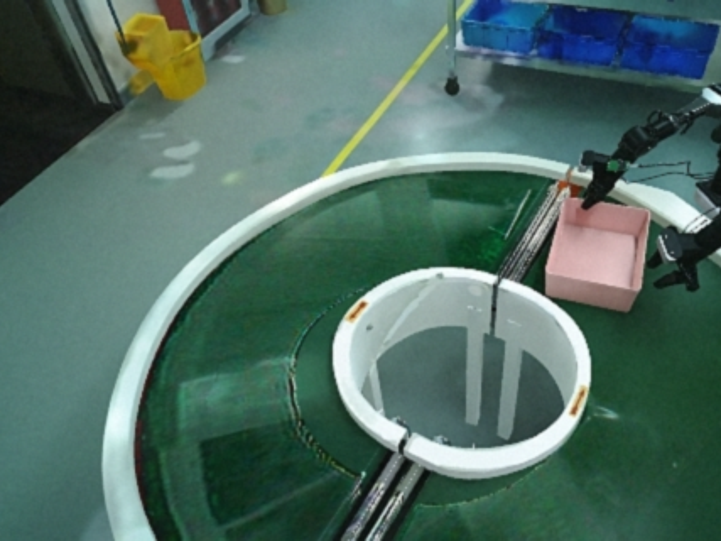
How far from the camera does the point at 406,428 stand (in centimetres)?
142.5

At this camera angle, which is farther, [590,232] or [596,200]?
[590,232]

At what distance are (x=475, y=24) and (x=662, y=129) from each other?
2.063 metres

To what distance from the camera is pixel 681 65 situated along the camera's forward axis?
2982 millimetres

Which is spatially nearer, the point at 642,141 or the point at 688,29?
the point at 642,141

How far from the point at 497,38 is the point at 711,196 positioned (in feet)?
6.024

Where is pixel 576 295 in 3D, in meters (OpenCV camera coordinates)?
(0.561, 0.064, 1.593)

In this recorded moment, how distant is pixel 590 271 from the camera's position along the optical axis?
1679 millimetres

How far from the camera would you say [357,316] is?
63.68 inches

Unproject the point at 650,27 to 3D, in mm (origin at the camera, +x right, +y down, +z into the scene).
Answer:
(1511, -1260, 3185)

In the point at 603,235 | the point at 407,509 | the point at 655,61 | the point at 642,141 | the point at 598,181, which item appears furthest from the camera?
the point at 655,61

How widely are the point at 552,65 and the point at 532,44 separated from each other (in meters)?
0.201

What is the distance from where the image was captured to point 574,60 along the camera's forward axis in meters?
3.223

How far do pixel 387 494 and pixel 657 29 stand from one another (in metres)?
2.905

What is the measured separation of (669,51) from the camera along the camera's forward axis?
2964 millimetres

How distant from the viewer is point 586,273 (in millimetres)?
1676

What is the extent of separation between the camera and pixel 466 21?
3.348 metres
